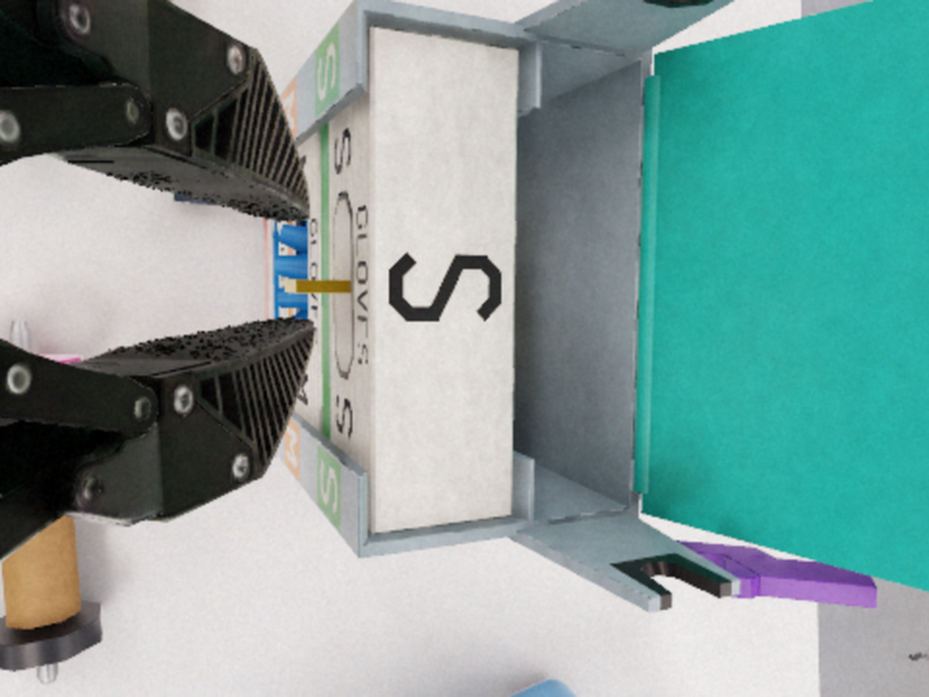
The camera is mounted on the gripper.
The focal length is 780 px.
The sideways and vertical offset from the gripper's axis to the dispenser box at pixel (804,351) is 13.4 cm to the right and 2.2 cm down.
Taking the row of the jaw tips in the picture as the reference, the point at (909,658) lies below it.
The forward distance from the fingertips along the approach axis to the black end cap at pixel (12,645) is 10.2 cm.
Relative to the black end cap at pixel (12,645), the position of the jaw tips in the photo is higher.
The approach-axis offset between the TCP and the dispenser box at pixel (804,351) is 2.3 cm.
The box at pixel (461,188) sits 22.2 cm from the camera.
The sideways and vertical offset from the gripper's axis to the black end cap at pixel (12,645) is 18.6 cm to the left and 16.4 cm down.
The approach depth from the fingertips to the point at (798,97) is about 2.6 cm.
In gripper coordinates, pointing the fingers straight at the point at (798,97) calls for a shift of 13.1 cm to the right and 4.5 cm up.
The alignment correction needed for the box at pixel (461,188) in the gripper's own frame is 3.9 cm to the right and 2.3 cm up.
